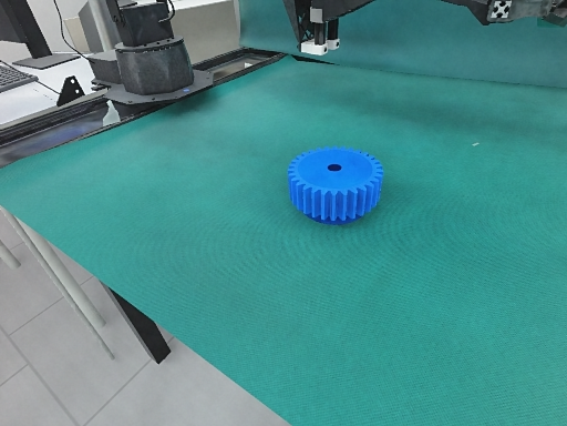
lens-to-blue gear at (313, 186) distance = 305 millimetres
the blue gear at (313, 186) / pixel (106, 384) distance = 1008 millimetres
pixel (162, 63) distance from lens = 559 millimetres
extra camera distance pixel (224, 378) compared to pixel (2, 195) = 518 millimetres
closer to camera (pixel (484, 63) vs pixel (106, 384)) = pixel (484, 63)
nearest pick (pixel (179, 326), pixel (112, 36)) = pixel (179, 326)
